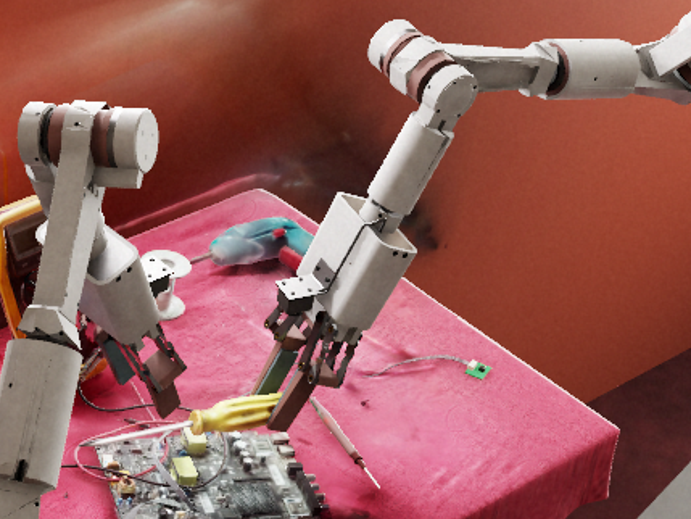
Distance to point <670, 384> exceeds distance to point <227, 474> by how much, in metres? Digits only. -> 1.62
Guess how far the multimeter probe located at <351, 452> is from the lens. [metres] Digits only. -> 2.17
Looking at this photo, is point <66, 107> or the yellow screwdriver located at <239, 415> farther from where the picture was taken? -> yellow screwdriver located at <239, 415>
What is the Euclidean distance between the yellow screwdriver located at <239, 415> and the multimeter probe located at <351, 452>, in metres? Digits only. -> 0.28
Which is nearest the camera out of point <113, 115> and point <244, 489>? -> point <113, 115>
